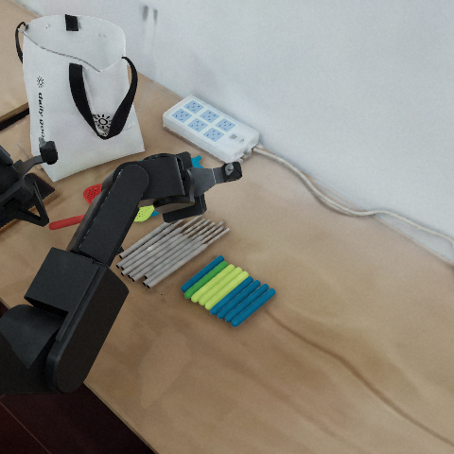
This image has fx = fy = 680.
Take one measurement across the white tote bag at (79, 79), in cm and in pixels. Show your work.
Physical size ~ 29.2 cm
Edge pixels: (70, 15), (92, 166)
Size in the image = sqrt((92 - 70)**2 + (166 - 15)**2) = 153 px
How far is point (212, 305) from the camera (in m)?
1.146
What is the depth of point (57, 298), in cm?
87.0
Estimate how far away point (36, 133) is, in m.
1.347
